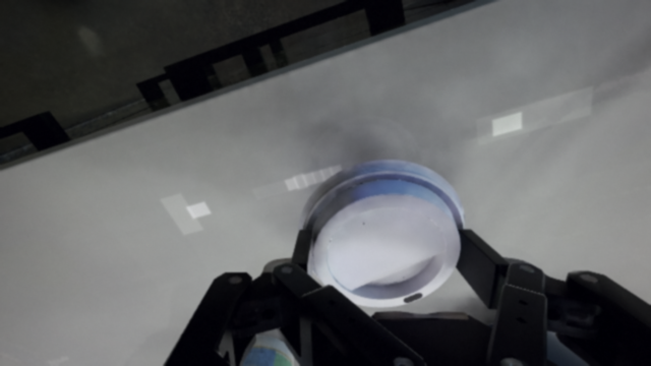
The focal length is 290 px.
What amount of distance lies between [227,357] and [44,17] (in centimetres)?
134.2

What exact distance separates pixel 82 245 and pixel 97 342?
4.80 inches

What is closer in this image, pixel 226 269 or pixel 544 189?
pixel 544 189

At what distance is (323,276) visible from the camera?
15.7 cm

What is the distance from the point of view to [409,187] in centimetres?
13.9

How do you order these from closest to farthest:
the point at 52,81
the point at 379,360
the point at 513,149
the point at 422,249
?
the point at 379,360 → the point at 422,249 → the point at 513,149 → the point at 52,81

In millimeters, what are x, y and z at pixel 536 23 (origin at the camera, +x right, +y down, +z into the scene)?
(110, -83, 153)

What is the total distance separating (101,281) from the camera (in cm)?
24.1

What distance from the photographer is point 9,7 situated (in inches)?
36.30

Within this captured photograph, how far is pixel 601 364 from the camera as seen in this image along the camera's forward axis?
9.7 centimetres

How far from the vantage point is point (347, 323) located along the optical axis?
0.262 feet

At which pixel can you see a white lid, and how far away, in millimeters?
[359,216], 140 millimeters

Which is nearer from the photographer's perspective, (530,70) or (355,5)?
(530,70)

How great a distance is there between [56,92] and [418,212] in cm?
138.9

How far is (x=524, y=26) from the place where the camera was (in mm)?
154

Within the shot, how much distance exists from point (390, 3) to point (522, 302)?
9.65 inches

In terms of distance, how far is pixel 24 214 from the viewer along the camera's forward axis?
0.210m

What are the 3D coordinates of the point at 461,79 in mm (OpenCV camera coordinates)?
(77, -58, 166)
